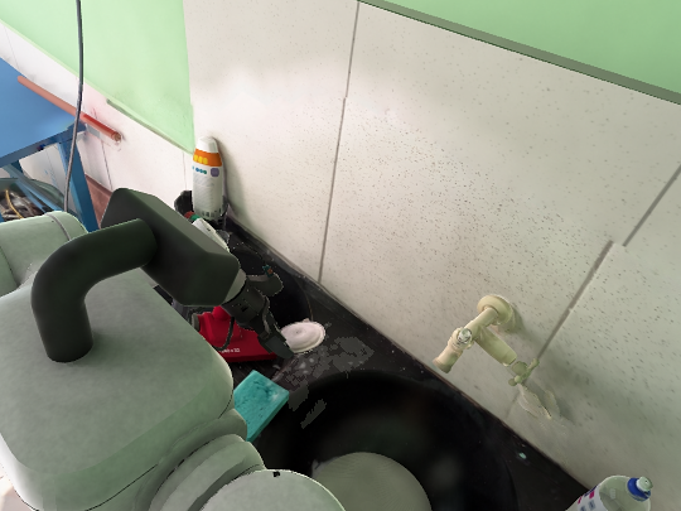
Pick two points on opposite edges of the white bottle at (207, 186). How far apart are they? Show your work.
Real span ≈ 21.1 cm
Endpoints: (207, 137), (207, 219)
Apparent span = 219 - 137 = 82 px
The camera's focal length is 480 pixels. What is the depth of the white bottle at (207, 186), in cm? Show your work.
Depth = focal length * real span / apparent span = 480 * 21.1 / 82 = 123.5 cm
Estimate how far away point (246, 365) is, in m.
1.128
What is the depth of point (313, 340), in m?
0.923
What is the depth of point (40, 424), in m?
0.318
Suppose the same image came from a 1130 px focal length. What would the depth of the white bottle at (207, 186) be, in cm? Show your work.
Depth = focal length * real span / apparent span = 1130 * 21.1 / 82 = 290.8 cm
